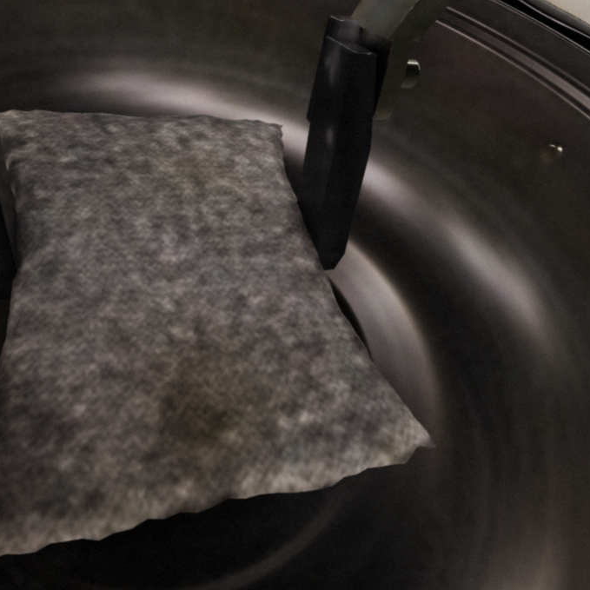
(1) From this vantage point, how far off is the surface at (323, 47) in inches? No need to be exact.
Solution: approximately 4 inches
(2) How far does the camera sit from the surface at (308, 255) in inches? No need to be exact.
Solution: approximately 5 inches
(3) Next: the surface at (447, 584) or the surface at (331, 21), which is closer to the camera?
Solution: the surface at (331, 21)
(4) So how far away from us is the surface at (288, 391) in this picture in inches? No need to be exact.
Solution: approximately 4 inches
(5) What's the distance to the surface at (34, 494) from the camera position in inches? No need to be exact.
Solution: approximately 3 inches
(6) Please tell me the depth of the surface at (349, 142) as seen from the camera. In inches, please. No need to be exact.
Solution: approximately 4 inches
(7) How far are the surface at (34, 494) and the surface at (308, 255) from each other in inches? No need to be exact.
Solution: approximately 3 inches
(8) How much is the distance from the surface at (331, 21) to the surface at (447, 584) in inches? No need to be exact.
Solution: approximately 6 inches
